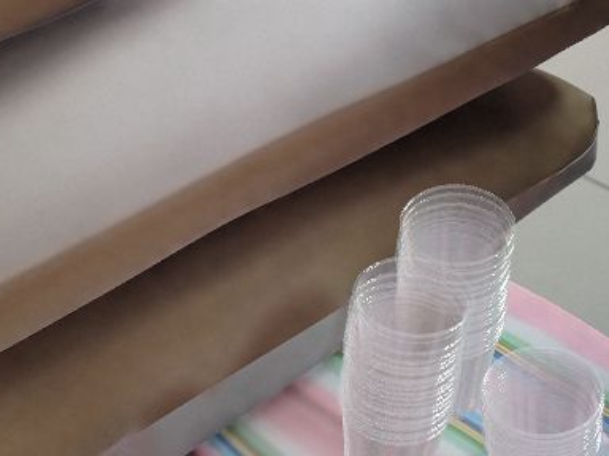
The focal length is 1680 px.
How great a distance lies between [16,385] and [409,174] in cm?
30.0

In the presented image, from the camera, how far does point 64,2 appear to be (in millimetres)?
842

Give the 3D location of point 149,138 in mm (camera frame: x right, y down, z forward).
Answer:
(-81, -47, 879)

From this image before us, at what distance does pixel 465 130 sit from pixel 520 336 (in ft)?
0.47

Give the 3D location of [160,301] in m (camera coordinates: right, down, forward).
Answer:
(-0.085, 0.044, 0.999)

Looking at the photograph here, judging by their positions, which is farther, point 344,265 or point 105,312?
point 344,265

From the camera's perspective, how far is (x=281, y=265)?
40.85 inches

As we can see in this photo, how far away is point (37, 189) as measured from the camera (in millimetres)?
845

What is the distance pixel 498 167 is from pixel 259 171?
0.27 metres

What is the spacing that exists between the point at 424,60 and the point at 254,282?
173mm

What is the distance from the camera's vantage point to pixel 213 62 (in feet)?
2.95

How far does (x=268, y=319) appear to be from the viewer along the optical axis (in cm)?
102.9

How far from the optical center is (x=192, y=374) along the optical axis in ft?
3.29

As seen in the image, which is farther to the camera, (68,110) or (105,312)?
(105,312)

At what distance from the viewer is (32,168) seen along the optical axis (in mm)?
844

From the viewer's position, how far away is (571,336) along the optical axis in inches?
43.47

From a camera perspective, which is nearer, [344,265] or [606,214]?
[344,265]
